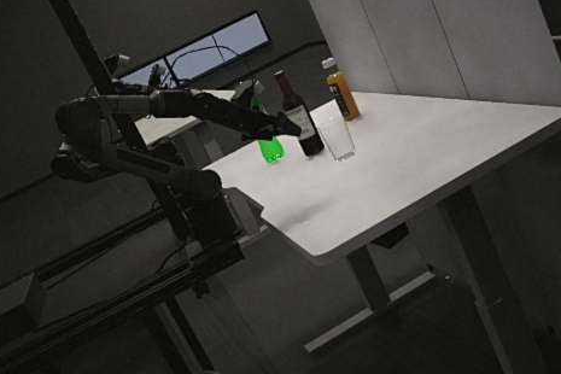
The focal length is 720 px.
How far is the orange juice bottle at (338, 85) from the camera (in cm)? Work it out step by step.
True size ≈ 17.1 cm
Edge pixels: (330, 66), (353, 119)
Size in the image = √((353 − 330)² + (119 − 66)²) = 58 px
Depth = focal length × true size ÷ size in the image = 720 × 17.1 ÷ 58 = 212.3 cm
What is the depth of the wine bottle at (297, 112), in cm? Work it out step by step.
True size ≈ 22.2 cm
Edge pixels: (282, 79), (316, 154)
Size in the image = √((316 − 282)² + (154 − 79)²) = 82 px
Depth = focal length × true size ÷ size in the image = 720 × 22.2 ÷ 82 = 194.9 cm
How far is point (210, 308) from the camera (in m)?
3.29
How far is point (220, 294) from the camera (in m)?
3.39
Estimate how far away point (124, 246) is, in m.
1.98
